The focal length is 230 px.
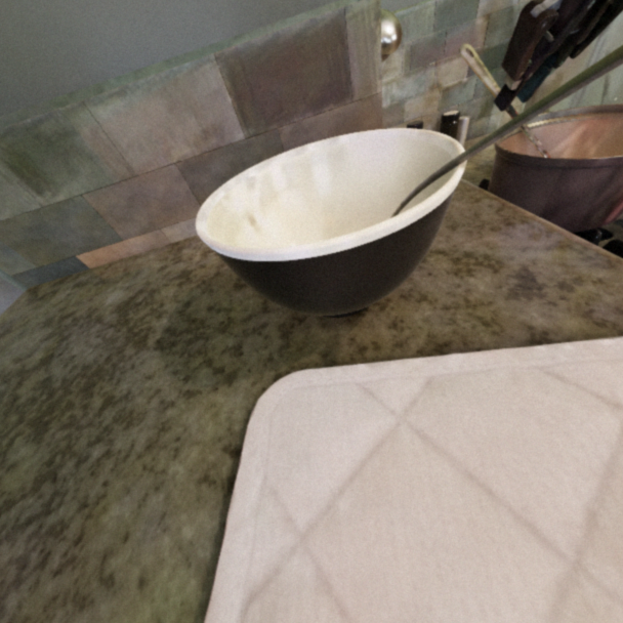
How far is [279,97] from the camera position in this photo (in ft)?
0.672

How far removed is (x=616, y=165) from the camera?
8.88 inches

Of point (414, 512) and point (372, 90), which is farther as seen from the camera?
point (372, 90)

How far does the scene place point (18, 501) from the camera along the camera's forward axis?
0.109 m

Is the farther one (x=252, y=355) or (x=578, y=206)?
(x=578, y=206)

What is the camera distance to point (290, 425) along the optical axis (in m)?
0.093

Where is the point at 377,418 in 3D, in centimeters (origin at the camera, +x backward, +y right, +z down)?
(-8.7, 2.6, 4.2)

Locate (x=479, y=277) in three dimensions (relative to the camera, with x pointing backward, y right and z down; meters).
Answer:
(-0.130, 0.096, -0.018)

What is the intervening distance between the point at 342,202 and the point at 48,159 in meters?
0.251

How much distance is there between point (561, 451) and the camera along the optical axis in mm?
66

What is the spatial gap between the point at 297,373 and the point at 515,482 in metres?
0.083

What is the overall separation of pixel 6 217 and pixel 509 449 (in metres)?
0.405

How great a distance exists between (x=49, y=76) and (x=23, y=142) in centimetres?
5.5

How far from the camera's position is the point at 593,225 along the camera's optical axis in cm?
27.4

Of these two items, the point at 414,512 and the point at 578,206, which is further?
the point at 578,206

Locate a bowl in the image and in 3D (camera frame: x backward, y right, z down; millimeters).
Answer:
(332, 254), at (-70, 7, -16)

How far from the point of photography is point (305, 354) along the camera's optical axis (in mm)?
125

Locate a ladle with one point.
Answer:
[490, 85]

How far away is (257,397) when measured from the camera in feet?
0.375
